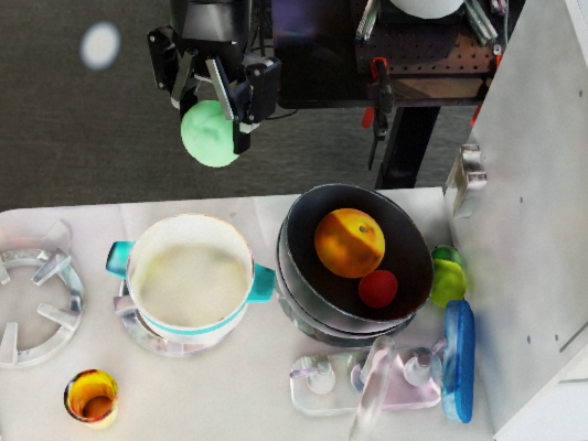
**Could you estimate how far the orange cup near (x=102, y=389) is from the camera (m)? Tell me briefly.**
I'd estimate 0.811 meters.

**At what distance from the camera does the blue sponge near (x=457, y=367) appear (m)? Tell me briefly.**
It's about 0.794 meters away.

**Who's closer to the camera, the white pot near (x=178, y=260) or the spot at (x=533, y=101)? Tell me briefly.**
The spot at (x=533, y=101) is the nearer one.

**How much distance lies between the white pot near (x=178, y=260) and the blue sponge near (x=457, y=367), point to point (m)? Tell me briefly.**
About 0.310 meters apart.

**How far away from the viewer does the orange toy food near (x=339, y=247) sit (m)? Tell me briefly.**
0.847 meters.

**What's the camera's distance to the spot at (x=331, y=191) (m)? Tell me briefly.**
Approximately 0.884 meters.

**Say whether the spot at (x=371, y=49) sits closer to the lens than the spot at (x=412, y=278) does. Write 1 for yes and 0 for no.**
0

